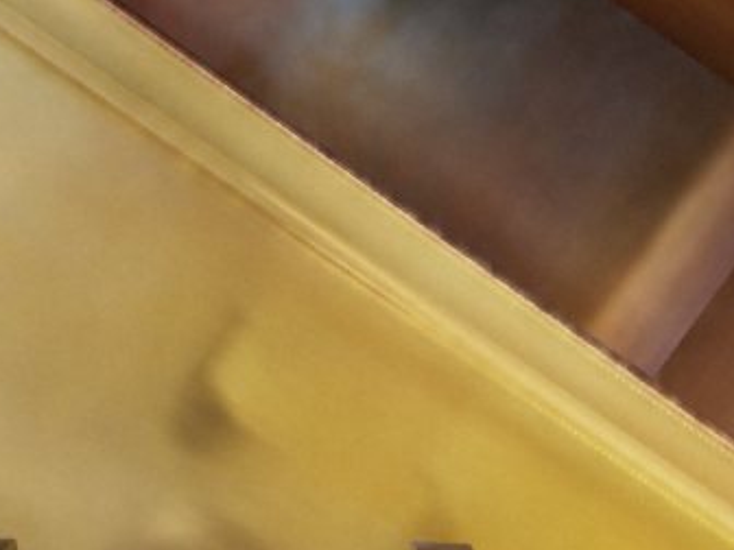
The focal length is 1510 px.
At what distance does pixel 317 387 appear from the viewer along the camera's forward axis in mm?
199

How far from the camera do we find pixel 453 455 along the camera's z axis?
203 mm

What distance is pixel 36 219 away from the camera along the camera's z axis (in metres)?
0.192

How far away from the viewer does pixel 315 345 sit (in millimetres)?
199

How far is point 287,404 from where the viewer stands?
19.9 centimetres

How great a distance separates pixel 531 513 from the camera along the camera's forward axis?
0.672 ft

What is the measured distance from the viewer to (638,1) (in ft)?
1.179

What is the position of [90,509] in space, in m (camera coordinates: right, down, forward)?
(-0.036, 0.030, 0.198)

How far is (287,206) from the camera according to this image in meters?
0.209

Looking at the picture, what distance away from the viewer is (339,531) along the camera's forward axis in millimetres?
202

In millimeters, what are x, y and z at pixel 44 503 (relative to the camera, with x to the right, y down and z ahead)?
(-42, 30, 197)

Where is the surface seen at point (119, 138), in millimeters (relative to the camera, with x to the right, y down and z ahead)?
(-32, -18, 192)
